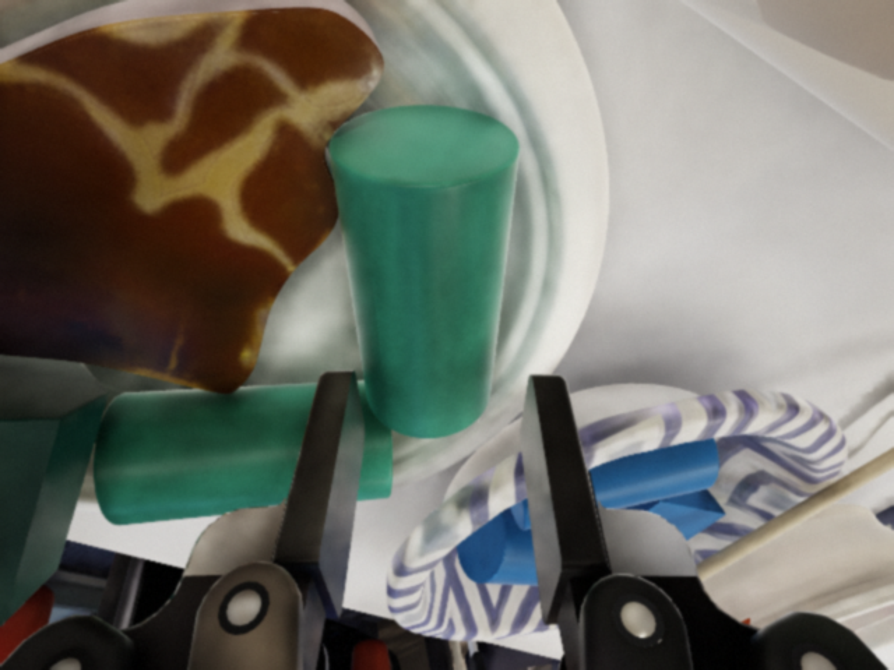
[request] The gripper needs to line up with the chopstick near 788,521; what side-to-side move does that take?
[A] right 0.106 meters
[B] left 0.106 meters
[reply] [A]
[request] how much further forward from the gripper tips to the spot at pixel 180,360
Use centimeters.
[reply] 0.6 centimeters
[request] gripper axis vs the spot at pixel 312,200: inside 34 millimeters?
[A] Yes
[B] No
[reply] [B]
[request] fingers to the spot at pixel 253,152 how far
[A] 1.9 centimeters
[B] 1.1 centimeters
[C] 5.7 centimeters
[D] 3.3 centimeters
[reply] [C]
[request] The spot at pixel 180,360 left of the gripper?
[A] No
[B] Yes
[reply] [B]
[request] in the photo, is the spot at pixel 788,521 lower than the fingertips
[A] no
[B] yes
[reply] [B]
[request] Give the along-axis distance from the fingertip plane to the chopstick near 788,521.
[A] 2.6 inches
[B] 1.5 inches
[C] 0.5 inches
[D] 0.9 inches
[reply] [C]
